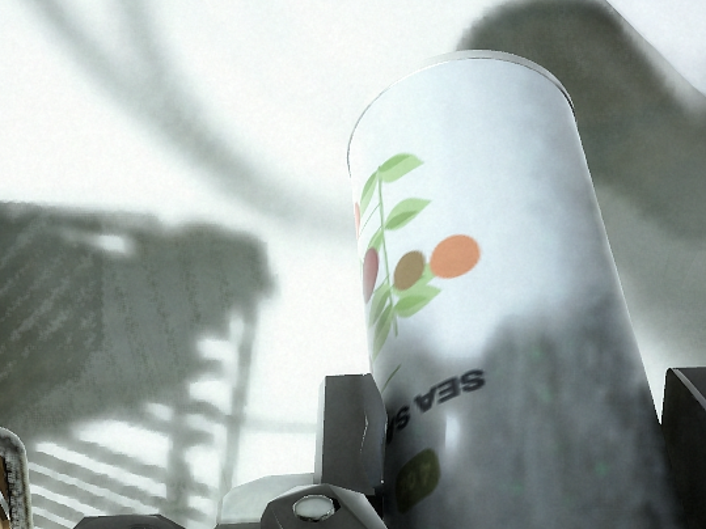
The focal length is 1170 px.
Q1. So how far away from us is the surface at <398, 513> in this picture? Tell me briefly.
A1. It's 15.2 cm away.

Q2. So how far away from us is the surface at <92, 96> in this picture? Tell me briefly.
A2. It's 27.5 cm away.

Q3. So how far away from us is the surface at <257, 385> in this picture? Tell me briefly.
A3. It's 36.6 cm away.

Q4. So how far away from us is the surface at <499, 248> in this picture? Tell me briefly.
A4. It's 16.6 cm away.

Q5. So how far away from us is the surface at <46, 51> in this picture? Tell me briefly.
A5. It's 26.5 cm away.

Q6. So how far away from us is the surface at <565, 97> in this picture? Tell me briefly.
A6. It's 20.1 cm away.

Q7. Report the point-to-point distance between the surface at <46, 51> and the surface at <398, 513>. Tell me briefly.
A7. My estimate is 15.8 cm.

